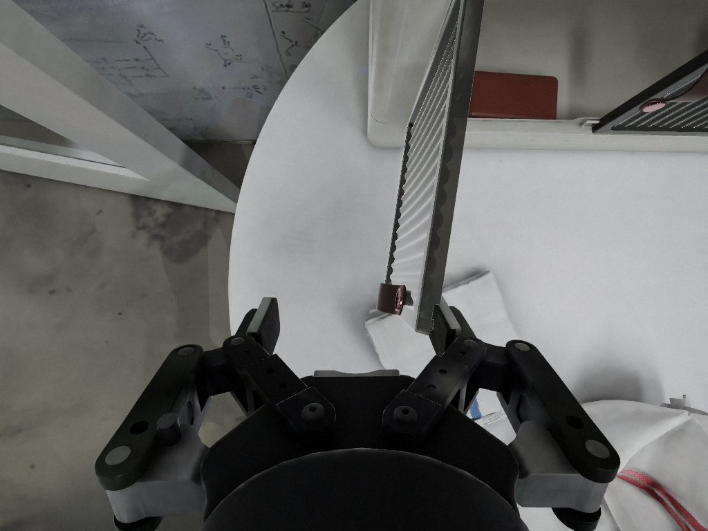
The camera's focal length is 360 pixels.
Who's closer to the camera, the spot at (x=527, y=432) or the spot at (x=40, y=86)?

The spot at (x=527, y=432).

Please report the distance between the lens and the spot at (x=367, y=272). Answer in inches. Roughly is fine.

17 inches.

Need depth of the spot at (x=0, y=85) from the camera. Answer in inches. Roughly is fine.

16 inches.

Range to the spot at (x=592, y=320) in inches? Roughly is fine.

17 inches.

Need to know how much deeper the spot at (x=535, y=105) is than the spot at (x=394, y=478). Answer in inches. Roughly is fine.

13 inches.

